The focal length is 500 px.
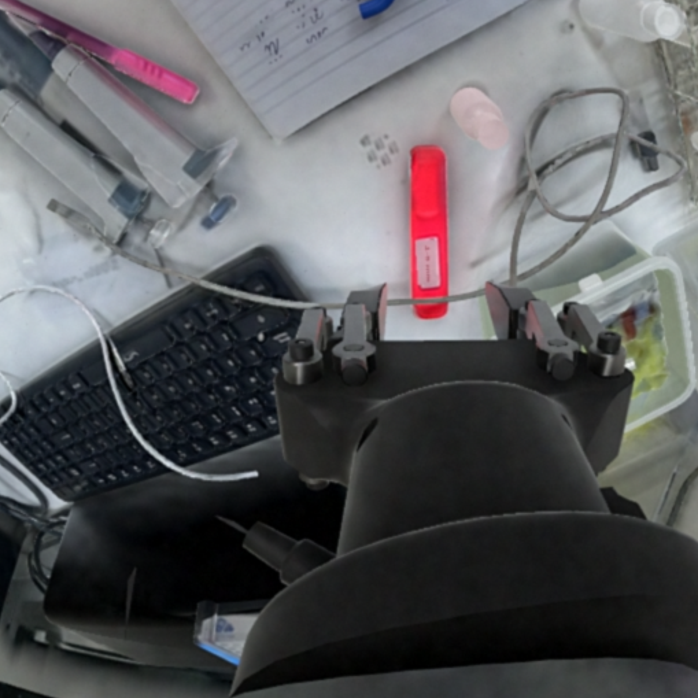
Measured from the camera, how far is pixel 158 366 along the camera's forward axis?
0.333m

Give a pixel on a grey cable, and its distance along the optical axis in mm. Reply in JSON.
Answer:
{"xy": [532, 183], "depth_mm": 243}

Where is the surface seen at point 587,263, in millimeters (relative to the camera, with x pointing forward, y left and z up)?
(261, -137, 47)

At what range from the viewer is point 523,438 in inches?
2.94

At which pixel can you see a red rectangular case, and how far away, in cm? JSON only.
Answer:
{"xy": [424, 195], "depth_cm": 25.8}

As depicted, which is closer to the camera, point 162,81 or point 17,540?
point 162,81

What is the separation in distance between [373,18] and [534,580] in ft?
0.748

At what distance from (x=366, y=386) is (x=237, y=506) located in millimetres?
276

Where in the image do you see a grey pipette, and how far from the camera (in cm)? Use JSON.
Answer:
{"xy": [122, 206], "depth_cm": 25.5}

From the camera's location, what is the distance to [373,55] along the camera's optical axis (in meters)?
0.204

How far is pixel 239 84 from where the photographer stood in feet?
0.733

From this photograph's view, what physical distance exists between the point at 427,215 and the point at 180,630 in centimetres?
33.8

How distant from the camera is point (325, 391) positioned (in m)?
0.118

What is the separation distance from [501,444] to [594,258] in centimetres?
23.2

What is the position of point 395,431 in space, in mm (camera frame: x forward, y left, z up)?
(87, -8, -15)

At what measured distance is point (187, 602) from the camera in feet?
1.028

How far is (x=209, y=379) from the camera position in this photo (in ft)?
1.102

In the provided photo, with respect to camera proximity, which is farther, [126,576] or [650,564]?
[126,576]

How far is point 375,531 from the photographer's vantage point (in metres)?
0.067
